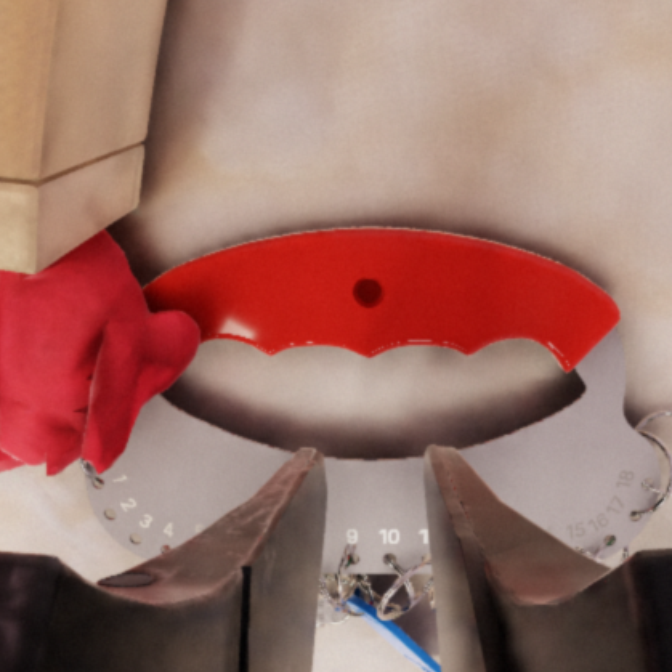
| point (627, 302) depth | 15.9 cm |
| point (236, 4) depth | 14.0 cm |
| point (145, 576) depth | 7.4 cm |
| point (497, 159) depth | 14.9 cm |
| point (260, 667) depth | 8.0 cm |
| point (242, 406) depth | 17.7 cm |
